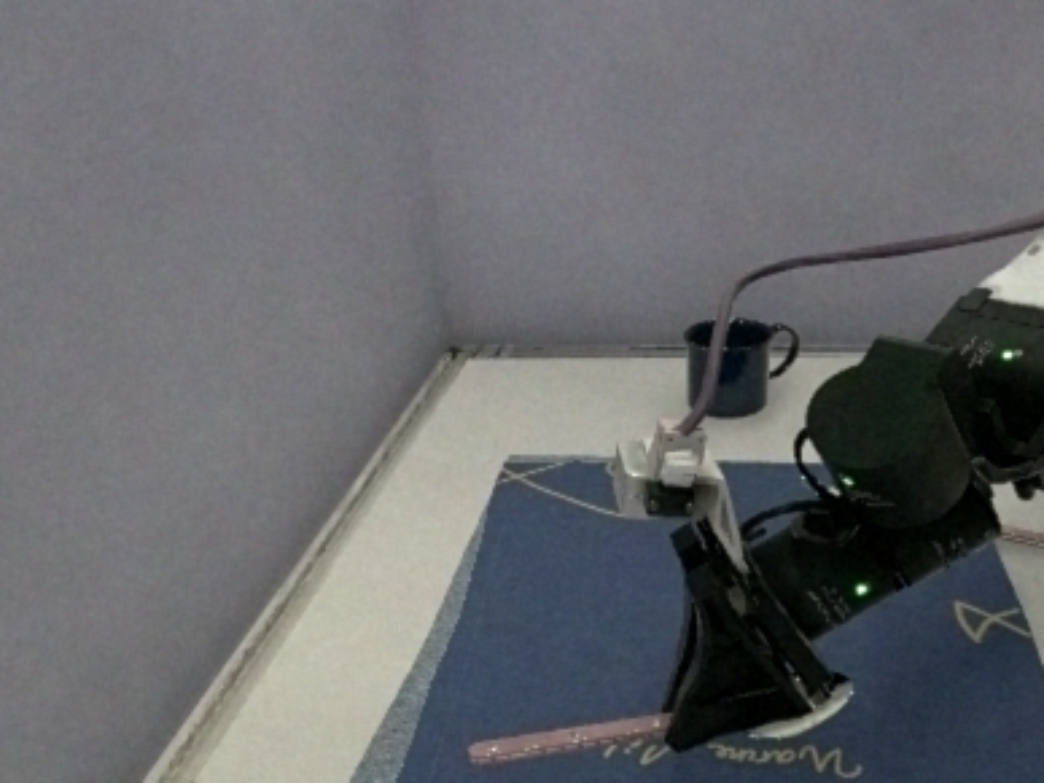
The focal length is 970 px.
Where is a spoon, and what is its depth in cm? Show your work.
Position in the image: (496, 749)
Endpoints: (471, 755), (666, 725)
Size in pixels = sqrt((666 - 471)**2 + (755 - 725)**2) = 197 px
Physical size ~ 11.0 cm
Depth = focal length * physical size / size in pixels = 970 * 11.0 / 197 = 54.2 cm
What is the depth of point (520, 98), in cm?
114.8
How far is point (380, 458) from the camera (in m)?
1.047
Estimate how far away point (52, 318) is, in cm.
55.6
